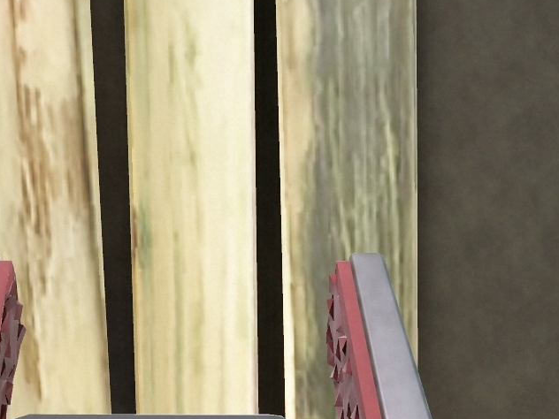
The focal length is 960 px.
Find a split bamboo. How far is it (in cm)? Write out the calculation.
Position in the image: (198, 83)
Opposite edges: (128, 145), (255, 144)
Size in pixels = sqrt((255 - 128)^2 + (145 - 144)^2) = 127 px
Actual size ≈ 3.6 cm
Depth = focal length * actual size / size in pixels = 960 * 3.6 / 127 = 27.2 cm
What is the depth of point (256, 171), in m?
0.29
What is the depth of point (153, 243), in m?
0.27
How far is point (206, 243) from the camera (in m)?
0.27
